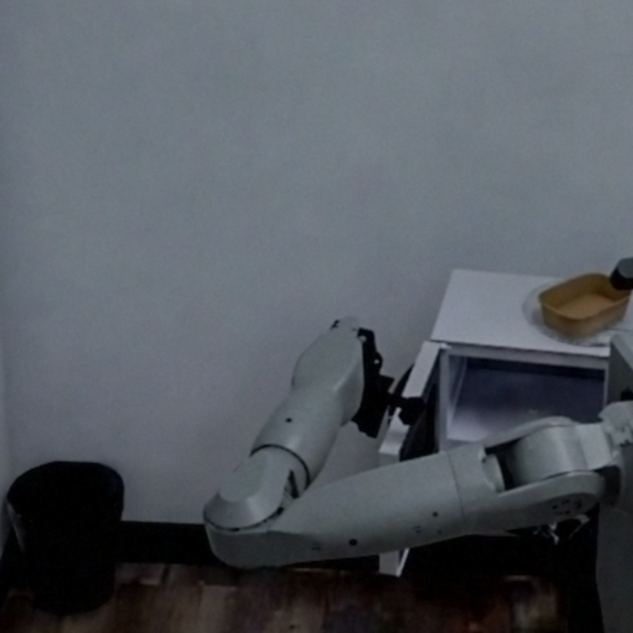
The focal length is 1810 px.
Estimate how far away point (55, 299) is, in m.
3.94
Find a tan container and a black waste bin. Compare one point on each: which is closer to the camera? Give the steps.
Tan container: at (583, 310), depth: about 326.6 cm
Black waste bin: at (62, 498), depth: about 412.3 cm
Comparison: 326.6 < 412.3
Closer to the camera: tan container
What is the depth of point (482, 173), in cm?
376.1
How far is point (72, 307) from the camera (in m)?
3.94
